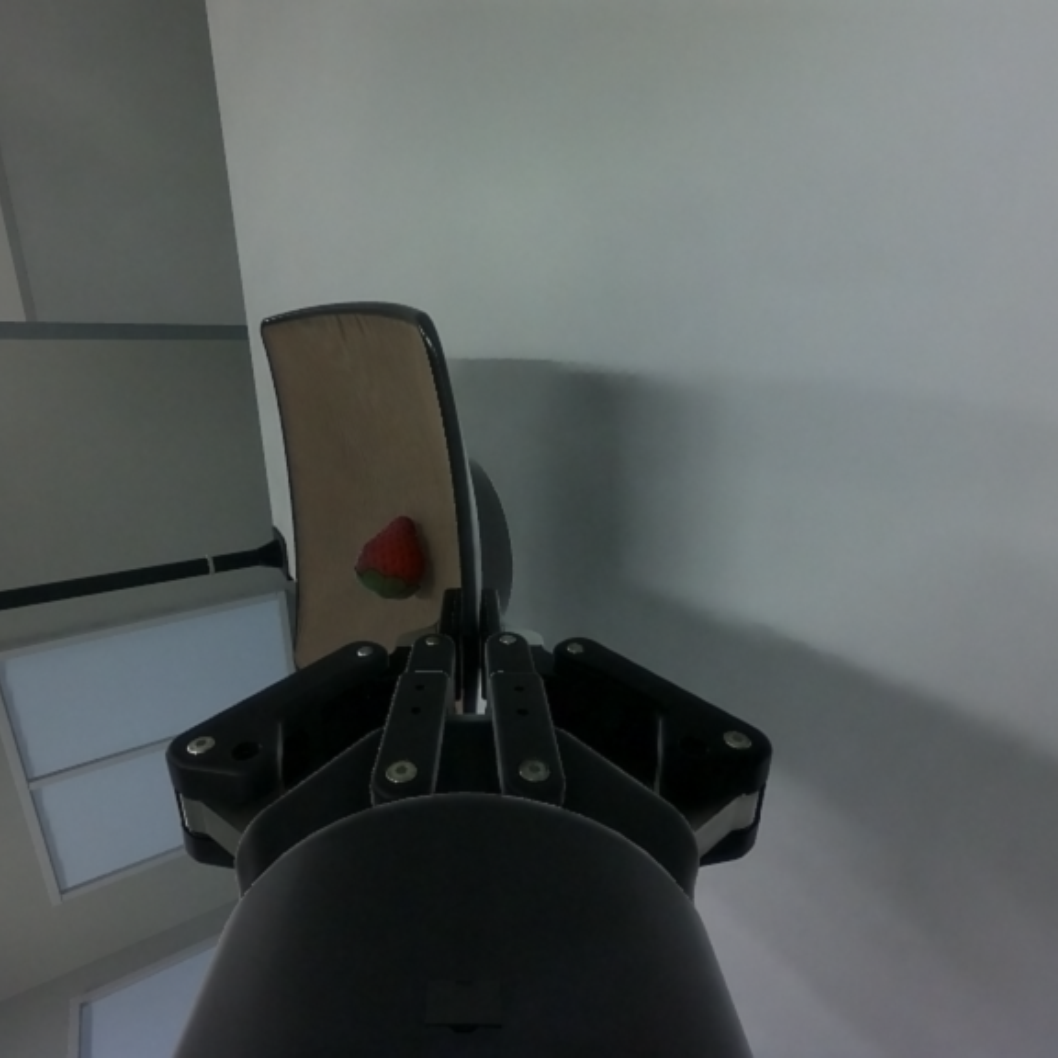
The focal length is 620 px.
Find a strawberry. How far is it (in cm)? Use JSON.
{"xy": [397, 575], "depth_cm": 27.2}
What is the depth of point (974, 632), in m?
0.171
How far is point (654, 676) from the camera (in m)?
0.153
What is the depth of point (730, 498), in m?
0.233
